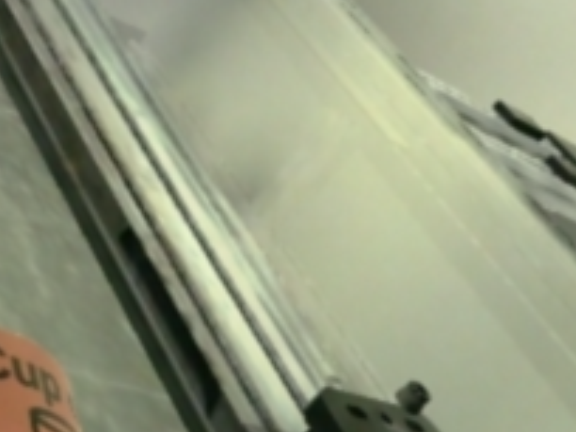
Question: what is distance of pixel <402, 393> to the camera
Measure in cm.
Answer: about 44.3 centimetres

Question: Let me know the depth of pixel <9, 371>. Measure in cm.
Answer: about 23.3 centimetres

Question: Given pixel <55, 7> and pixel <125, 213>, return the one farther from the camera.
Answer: pixel <55, 7>

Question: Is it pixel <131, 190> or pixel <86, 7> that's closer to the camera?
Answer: pixel <131, 190>

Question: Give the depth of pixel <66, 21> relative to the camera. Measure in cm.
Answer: about 64.6 centimetres

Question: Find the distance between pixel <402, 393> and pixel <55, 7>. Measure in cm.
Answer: about 29.9 centimetres

